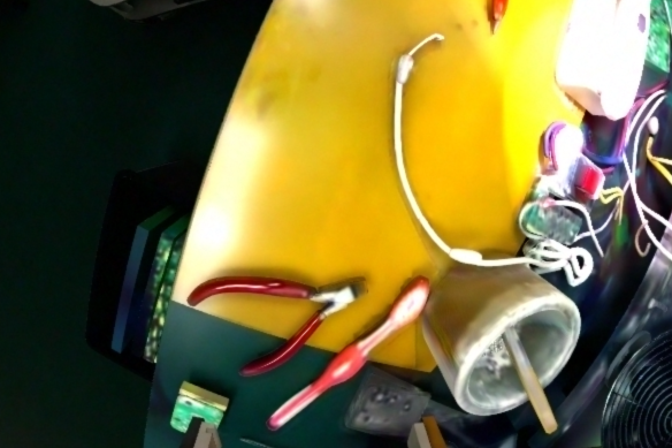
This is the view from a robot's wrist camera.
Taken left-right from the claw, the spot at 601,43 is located 19.6cm right.
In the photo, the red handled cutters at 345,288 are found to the right of the gripper.
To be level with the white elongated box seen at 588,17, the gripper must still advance 12.1cm.
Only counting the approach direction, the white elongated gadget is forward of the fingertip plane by 9.4cm.
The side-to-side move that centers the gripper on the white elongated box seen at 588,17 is 19.2cm right.
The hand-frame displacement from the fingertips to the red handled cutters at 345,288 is 2.2cm right, 2.4cm down and 13.8cm forward.
